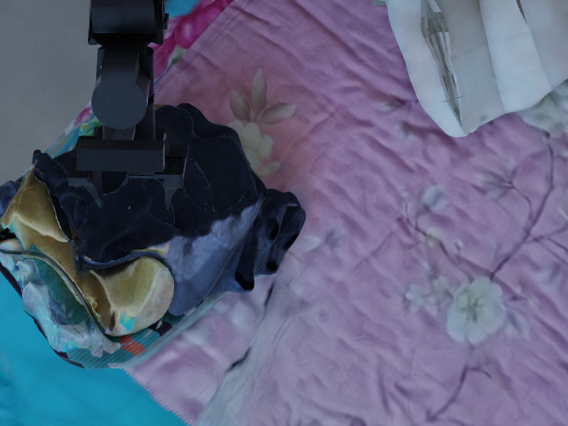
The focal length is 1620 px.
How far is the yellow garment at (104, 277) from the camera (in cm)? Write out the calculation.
Real size ~ 23.2 cm
Endpoints: (7, 205), (160, 318)
Apparent size = sqrt((160 - 7)**2 + (318 - 205)**2) = 190 px
Depth = focal length * real size / apparent size = 1620 * 23.2 / 190 = 197.8 cm
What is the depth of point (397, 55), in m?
2.154
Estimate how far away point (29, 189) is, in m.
1.963
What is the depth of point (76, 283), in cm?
194.6
